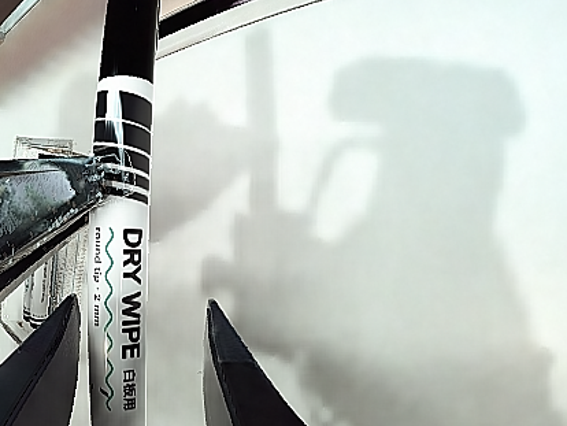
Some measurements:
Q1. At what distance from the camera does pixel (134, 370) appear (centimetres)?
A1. 8.7 centimetres

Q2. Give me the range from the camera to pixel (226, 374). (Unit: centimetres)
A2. 7.7 centimetres

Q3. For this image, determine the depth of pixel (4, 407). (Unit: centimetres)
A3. 5.3 centimetres

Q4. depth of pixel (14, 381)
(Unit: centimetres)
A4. 6.0 centimetres

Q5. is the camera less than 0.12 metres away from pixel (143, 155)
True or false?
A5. True

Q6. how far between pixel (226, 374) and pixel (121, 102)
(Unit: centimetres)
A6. 6.8 centimetres

